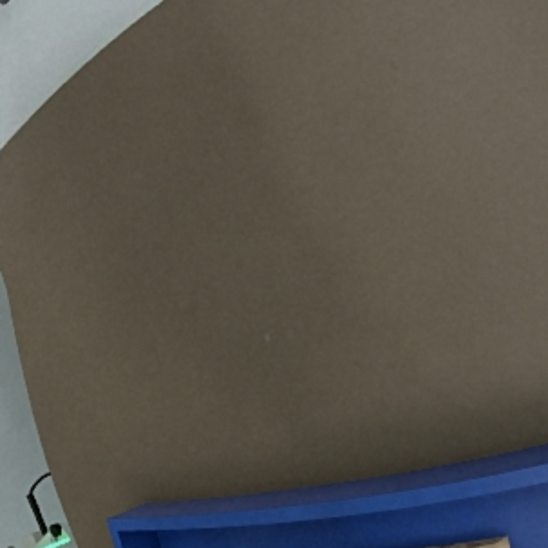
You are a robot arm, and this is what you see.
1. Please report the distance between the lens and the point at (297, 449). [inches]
10 inches
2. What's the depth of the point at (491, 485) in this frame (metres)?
0.18 metres
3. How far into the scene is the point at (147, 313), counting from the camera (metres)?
0.32 metres
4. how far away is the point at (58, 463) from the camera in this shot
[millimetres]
354 millimetres
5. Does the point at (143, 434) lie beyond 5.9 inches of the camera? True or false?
True
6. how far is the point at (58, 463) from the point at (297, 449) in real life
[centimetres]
22 centimetres
